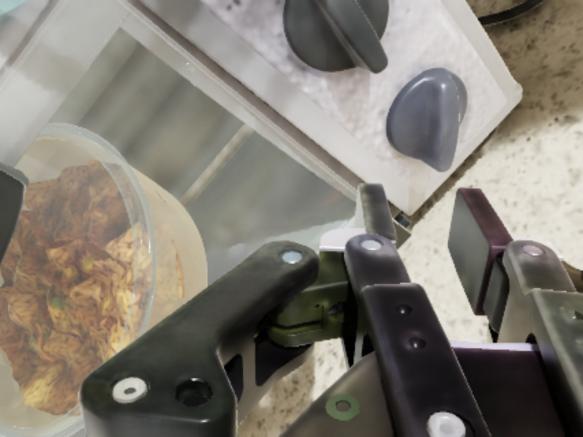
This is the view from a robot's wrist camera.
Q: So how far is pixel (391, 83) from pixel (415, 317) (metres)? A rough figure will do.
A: 0.14
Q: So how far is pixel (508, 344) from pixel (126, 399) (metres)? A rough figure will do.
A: 0.07
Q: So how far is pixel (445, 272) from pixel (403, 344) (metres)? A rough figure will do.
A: 0.21
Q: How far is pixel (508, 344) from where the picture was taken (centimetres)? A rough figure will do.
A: 10
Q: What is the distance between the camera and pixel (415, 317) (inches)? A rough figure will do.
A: 4
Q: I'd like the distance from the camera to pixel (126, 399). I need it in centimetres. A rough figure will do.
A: 8
